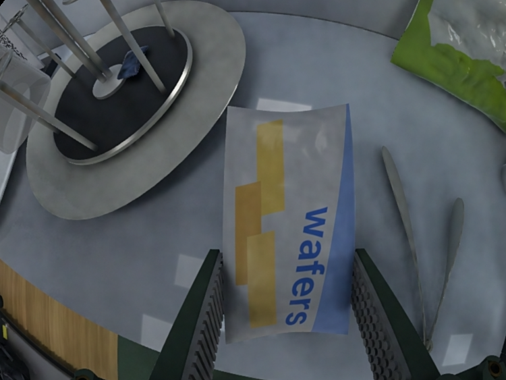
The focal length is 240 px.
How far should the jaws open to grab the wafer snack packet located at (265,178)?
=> Roughly 5.9 centimetres
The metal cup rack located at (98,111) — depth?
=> Roughly 16.7 centimetres
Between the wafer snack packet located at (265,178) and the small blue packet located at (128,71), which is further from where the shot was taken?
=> The small blue packet
